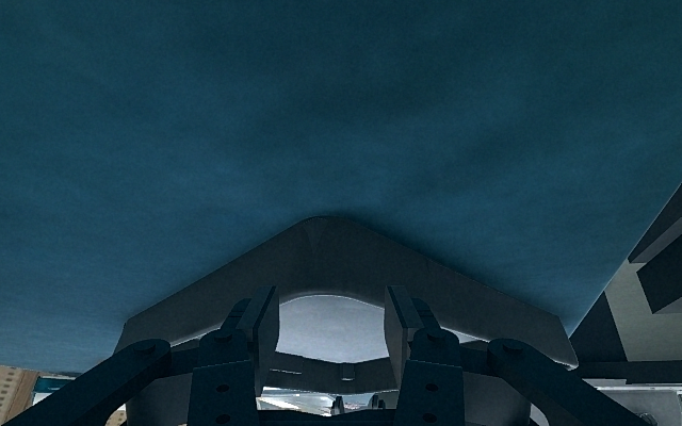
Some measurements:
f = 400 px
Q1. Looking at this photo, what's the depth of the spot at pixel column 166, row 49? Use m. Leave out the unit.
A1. 0.112

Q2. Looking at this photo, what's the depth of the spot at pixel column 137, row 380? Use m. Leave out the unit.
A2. 0.092

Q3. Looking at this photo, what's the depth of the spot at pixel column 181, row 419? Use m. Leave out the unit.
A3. 0.103

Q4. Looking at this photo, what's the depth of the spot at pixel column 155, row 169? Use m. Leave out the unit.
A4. 0.160

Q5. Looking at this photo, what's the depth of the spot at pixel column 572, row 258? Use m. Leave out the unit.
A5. 0.232

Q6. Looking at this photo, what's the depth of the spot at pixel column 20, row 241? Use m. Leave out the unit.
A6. 0.216

